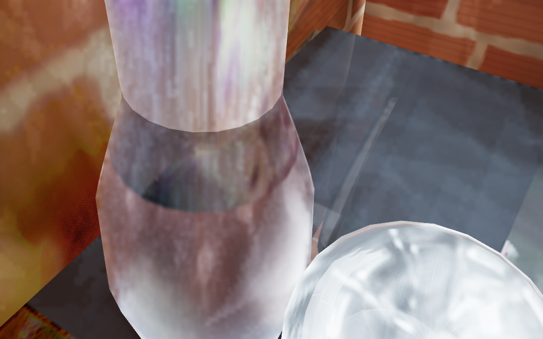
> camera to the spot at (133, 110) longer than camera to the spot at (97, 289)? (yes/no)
No.
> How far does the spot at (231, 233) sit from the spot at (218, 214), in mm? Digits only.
9
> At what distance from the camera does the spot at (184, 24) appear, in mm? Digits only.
95
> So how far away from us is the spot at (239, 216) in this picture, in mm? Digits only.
137
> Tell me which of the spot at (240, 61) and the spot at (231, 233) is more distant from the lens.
spot at (231, 233)
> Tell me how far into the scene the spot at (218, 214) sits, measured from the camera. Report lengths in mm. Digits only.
134
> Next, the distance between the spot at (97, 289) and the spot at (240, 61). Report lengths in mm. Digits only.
229
